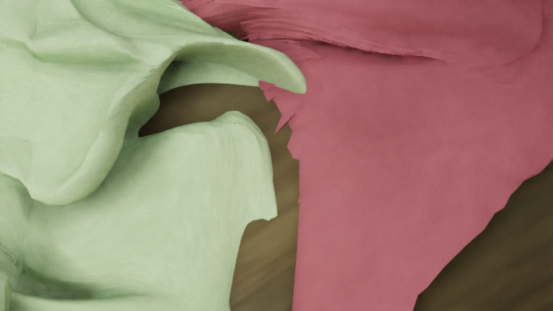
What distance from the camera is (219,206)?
192 millimetres

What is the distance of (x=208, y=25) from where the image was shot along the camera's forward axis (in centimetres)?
20.6

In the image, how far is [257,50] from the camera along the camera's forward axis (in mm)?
190

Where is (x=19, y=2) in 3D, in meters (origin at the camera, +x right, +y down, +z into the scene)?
(-0.083, -0.050, 0.175)

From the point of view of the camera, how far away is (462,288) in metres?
0.186

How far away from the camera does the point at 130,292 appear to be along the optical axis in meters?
0.177

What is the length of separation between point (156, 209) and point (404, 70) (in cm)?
9.8

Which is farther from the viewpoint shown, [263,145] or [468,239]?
[263,145]

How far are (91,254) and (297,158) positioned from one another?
7.9cm

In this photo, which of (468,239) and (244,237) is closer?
(468,239)

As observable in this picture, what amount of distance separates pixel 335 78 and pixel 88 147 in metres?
0.088

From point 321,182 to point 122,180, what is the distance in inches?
2.74

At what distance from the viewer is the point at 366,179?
0.597ft

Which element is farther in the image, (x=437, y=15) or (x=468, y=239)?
(x=437, y=15)

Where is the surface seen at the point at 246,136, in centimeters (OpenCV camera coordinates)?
(-1.1, -0.7, 19.7)

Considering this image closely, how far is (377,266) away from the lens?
0.558ft

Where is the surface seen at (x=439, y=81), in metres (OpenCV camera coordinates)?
(0.055, -0.025, 0.182)

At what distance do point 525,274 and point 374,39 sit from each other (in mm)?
97

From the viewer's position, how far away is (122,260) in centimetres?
17.8

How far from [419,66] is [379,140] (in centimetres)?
3.0

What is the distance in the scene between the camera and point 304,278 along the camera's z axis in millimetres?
186
